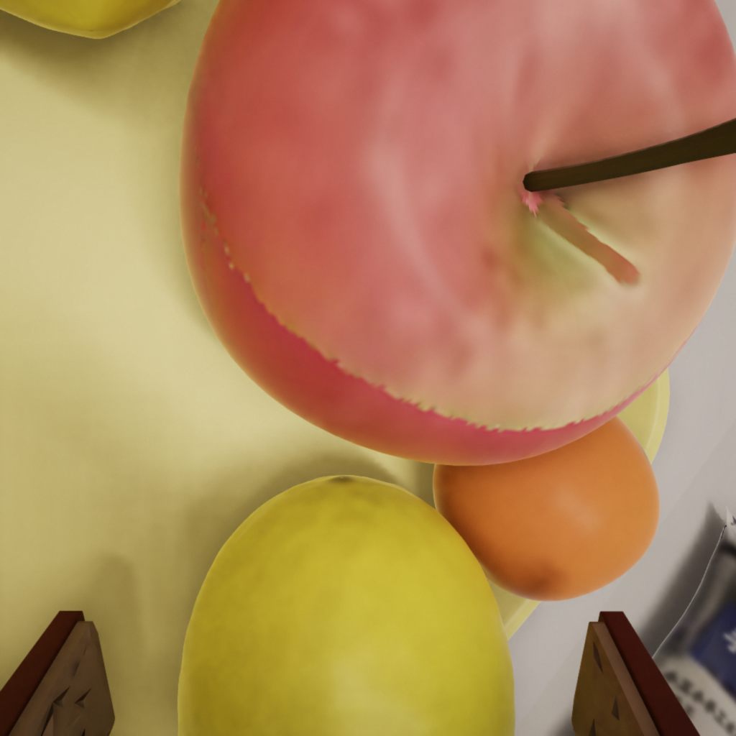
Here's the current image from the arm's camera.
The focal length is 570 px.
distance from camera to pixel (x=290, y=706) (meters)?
0.077 m
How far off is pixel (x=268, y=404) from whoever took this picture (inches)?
4.8 in
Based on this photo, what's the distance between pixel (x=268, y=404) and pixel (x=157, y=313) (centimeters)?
2.9 cm
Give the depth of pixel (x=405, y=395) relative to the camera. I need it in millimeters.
65 mm
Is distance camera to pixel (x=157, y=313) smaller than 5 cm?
no
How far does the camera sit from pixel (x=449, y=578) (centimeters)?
9.0 cm
